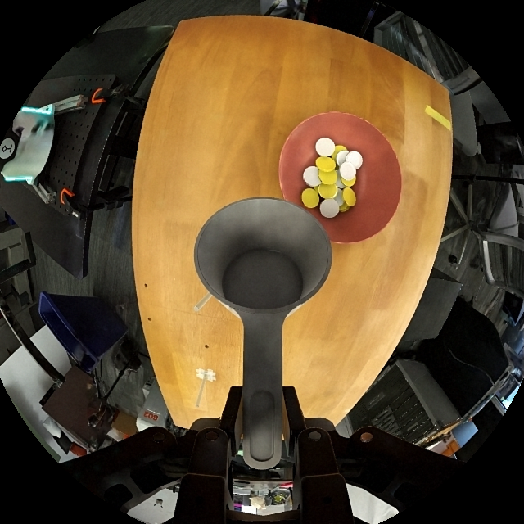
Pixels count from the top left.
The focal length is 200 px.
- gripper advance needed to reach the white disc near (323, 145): 0.133 meters
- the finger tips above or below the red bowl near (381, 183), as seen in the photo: below
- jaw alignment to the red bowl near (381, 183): 0.177 meters to the right, then 0.200 meters up
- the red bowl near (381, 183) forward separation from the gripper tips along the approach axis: 0.138 meters
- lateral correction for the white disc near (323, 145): 0.087 meters to the right
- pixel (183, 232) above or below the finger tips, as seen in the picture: above
